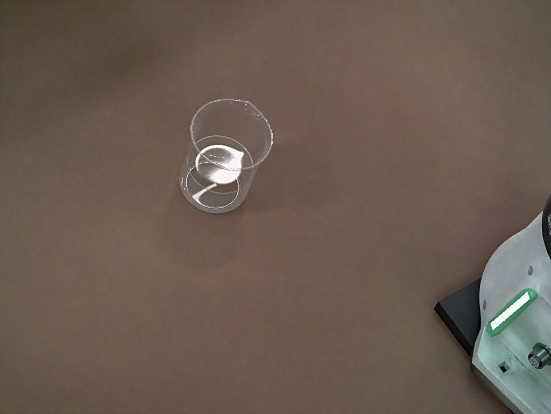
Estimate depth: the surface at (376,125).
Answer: Maybe 1.54 m.
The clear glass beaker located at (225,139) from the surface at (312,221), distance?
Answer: Approximately 0.09 m.
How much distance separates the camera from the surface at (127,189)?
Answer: Its depth is about 1.46 m.
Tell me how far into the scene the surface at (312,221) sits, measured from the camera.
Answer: The camera is 1.49 m from the surface at (312,221).
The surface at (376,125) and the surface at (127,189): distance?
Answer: Around 0.21 m.
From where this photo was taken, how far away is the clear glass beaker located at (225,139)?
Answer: It's 1.47 m away.
